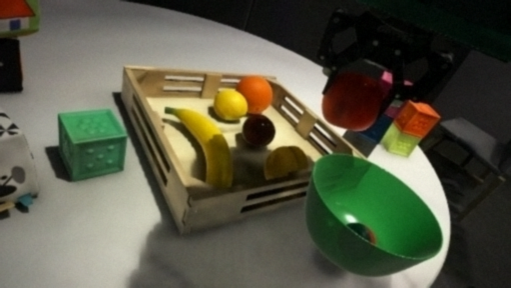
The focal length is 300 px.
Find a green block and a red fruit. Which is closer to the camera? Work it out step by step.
Green block: at (91, 151), depth ≈ 31.4 cm
Red fruit: at (343, 99), depth ≈ 36.8 cm
Comparison: 31.4 < 36.8
Answer: green block
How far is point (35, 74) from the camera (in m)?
0.459
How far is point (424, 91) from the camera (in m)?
0.340
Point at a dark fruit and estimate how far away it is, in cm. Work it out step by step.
Pixel: (263, 135)
Endpoints: (246, 119), (270, 142)
Span in pixels = √((270 − 246)² + (142 − 119)²) = 33 px
Actual span ≈ 5.2 cm
Distance = focal length × actual span / span in pixels = 300 × 5.2 / 33 = 47.3 cm
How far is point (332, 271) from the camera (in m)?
0.339
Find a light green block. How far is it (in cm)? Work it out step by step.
Pixel: (392, 143)
Endpoints: (393, 153), (405, 133)
Span in pixels = √((405 − 393)² + (153 − 133)²) = 23 px
Actual span ≈ 5.1 cm
Distance = focal length × actual span / span in pixels = 300 × 5.1 / 23 = 66.5 cm
